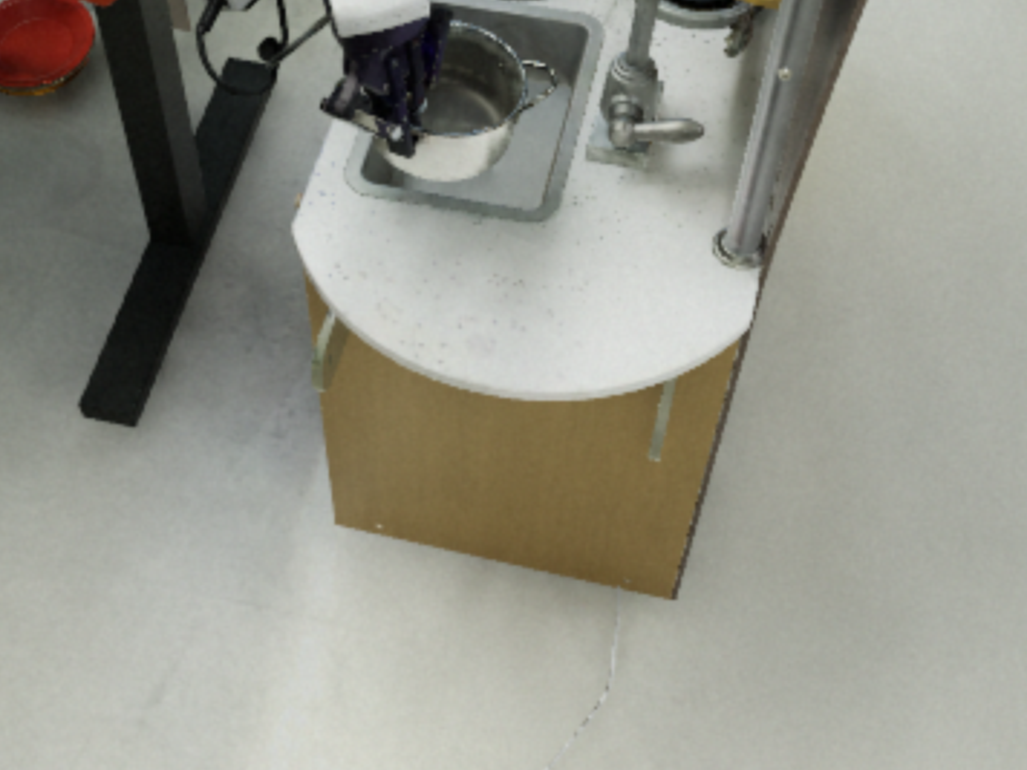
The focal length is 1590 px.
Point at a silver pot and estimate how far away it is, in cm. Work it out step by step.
Pixel: (465, 96)
Opposite edges: (420, 175), (510, 46)
Size in pixels = √((510 − 420)² + (175 − 46)²) = 157 px
Physical size ≈ 13.0 cm
Distance from the camera = focal length × physical size / size in pixels = 1590 × 13.0 / 157 = 131.7 cm
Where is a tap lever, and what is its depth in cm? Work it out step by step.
Pixel: (630, 122)
Opposite edges: (609, 125), (703, 125)
Size in pixels = 703 − 609 = 94 px
Physical size ≈ 7.5 cm
Distance from the camera = focal length × physical size / size in pixels = 1590 × 7.5 / 94 = 126.9 cm
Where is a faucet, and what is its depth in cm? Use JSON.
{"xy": [644, 10], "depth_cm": 124.5}
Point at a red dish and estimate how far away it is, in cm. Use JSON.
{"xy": [10, 38], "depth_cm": 223.0}
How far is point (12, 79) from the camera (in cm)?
217.9
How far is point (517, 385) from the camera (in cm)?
123.3
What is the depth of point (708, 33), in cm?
142.1
